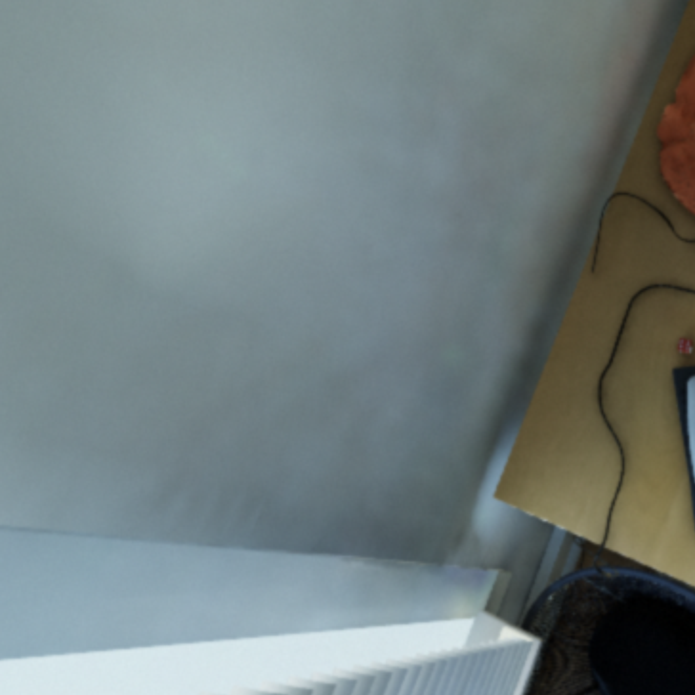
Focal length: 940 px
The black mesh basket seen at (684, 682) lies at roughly 1633 mm from the camera.
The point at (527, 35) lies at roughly 954 mm from the camera.
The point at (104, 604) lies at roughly 648 mm from the camera.
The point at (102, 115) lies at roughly 499 mm from the camera.
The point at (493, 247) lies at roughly 1070 mm from the camera.
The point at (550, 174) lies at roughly 1161 mm from the camera.
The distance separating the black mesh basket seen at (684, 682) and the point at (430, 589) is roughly 644 mm.
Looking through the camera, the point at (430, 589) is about 1263 mm away.
